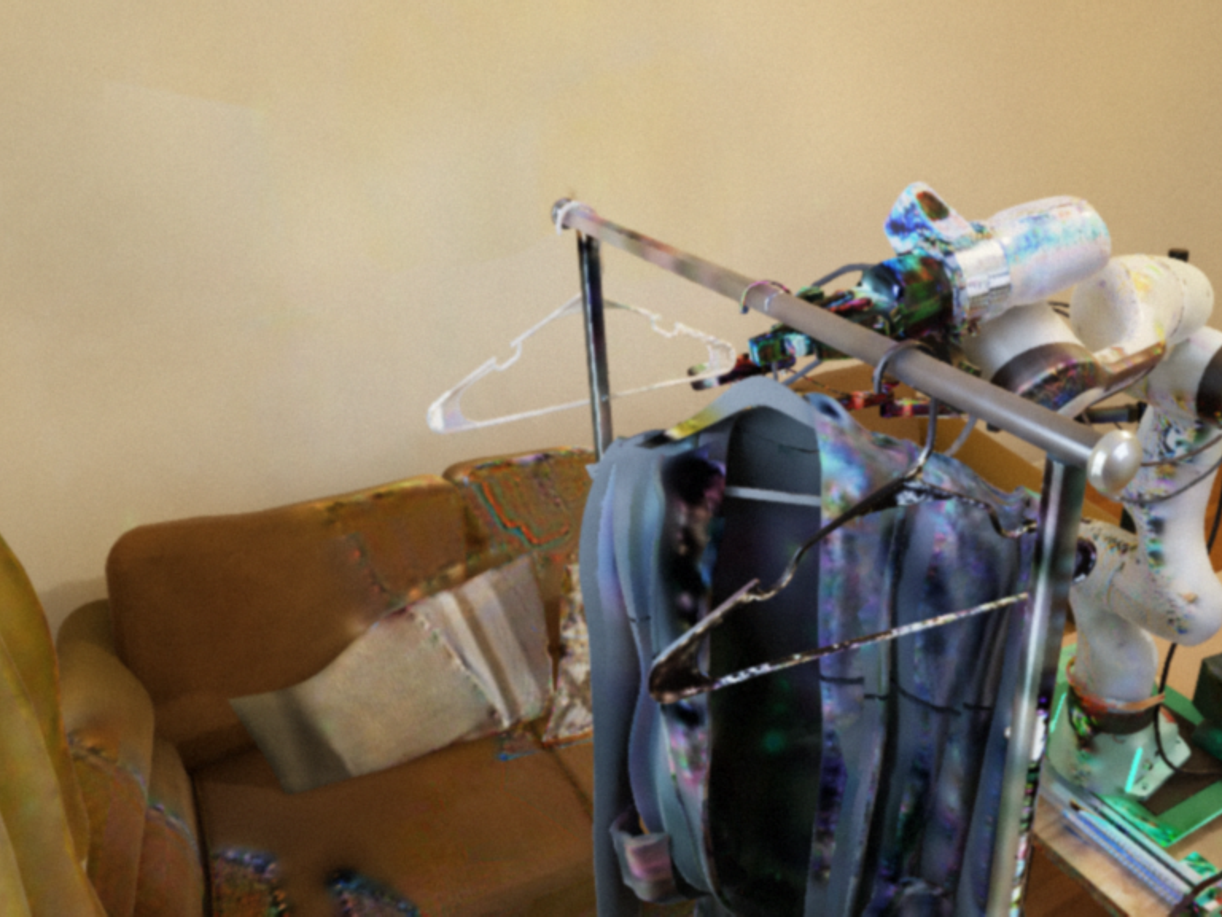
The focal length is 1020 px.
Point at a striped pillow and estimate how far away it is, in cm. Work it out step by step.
Position in the image: (444, 663)
Edges: (379, 619), (437, 751)
Apparent size = √((437 − 379)² + (751 − 619)²) = 144 px
Real size ≈ 29.1 cm
Distance from the camera = focal length × real size ÷ apparent size = 1020 × 29.1 ÷ 144 = 206.1 cm
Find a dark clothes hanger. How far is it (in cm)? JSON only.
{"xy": [675, 685], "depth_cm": 70.2}
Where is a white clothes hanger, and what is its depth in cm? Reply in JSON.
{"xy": [446, 409], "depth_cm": 113.2}
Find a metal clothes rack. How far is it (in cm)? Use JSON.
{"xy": [923, 373], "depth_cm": 65.2}
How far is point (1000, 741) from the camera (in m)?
0.89
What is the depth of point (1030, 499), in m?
0.82
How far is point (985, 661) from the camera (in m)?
0.87
